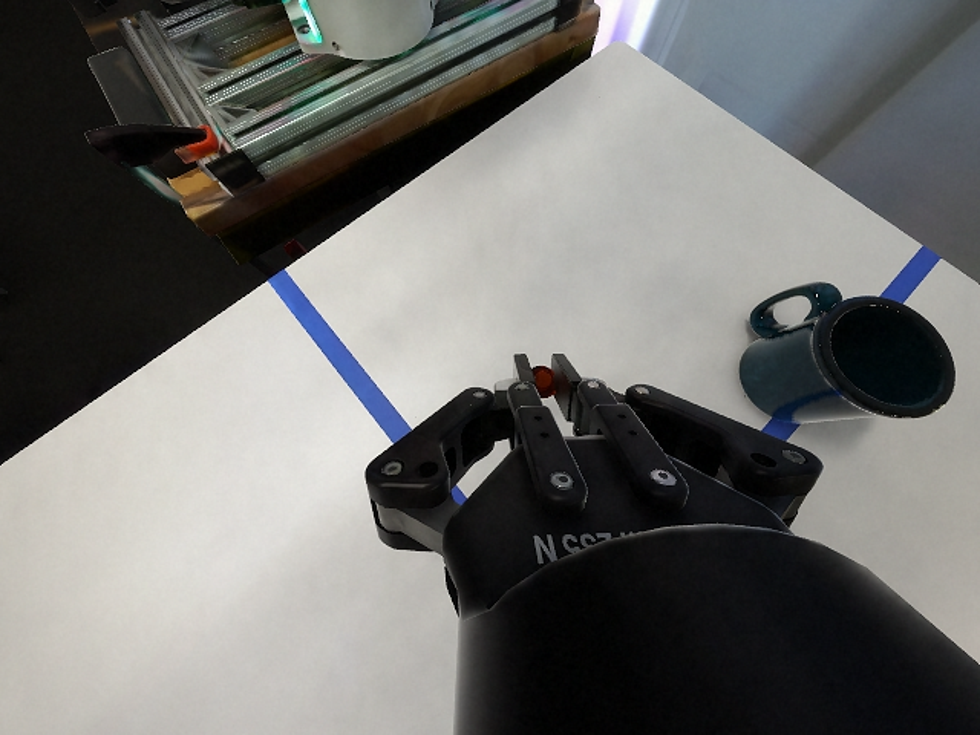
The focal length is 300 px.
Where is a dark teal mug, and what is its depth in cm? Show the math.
Location: (804, 369)
Endpoints: (843, 300), (848, 419)
Size in pixels = sqrt((848 - 843)**2 + (419 - 300)**2) = 119 px
True size ~ 10.1 cm
Depth = focal length * true size / size in pixels = 300 * 10.1 / 119 = 25.5 cm
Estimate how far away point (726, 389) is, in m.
0.328
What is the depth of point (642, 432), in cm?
9.2
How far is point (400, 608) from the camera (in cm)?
27.7
